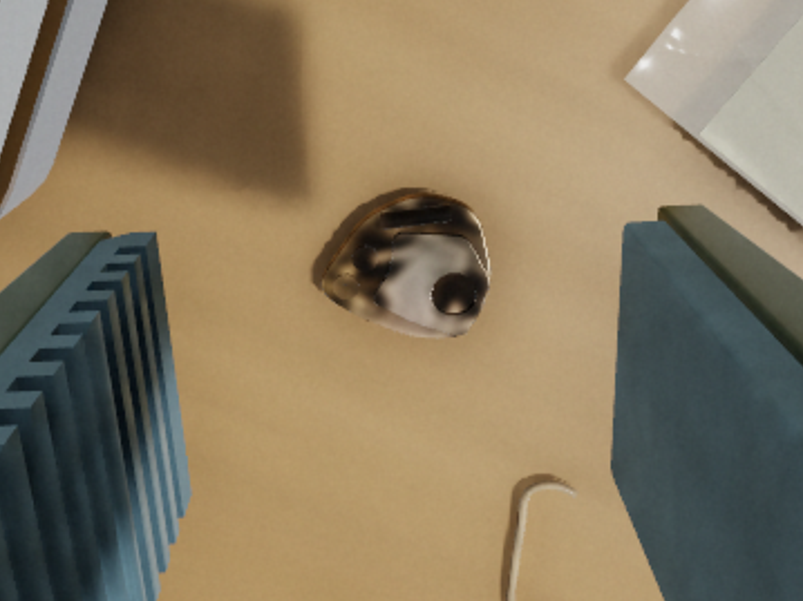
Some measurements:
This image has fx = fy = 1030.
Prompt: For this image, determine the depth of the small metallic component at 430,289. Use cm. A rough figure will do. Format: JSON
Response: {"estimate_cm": 13}

